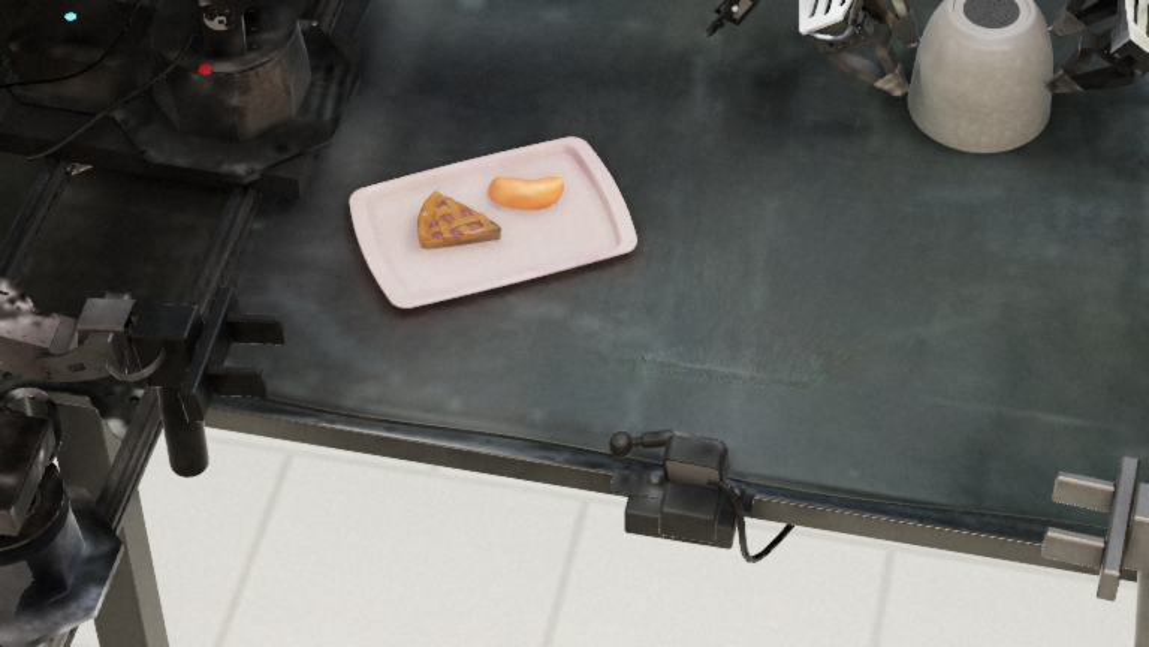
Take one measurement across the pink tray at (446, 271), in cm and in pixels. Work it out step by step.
True size ~ 22.6 cm
Edges: (362, 253), (619, 189)
Size in pixels = sqrt((619 - 362)**2 + (253 - 189)**2) = 265 px
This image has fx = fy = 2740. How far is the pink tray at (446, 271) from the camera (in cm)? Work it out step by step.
Depth = focal length * true size / size in pixels = 2740 * 22.6 / 265 = 233.7 cm
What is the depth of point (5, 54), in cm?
235.1
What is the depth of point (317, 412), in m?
2.166
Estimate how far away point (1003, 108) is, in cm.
232.8
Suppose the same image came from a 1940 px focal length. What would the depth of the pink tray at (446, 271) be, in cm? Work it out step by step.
Depth = focal length * true size / size in pixels = 1940 * 22.6 / 265 = 165.4 cm
